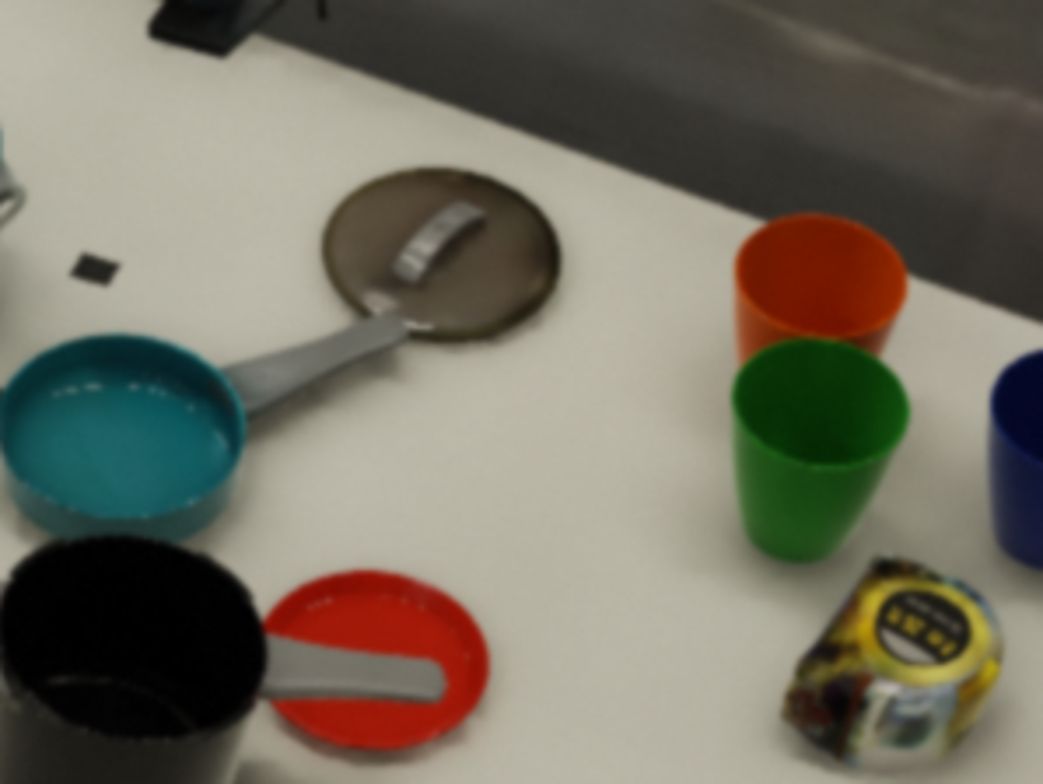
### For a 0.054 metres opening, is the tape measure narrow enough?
Nope.

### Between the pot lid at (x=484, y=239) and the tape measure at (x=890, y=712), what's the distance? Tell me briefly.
Looks like 0.34 metres.

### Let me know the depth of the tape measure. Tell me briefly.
Roughly 1.73 metres from the viewpoint.

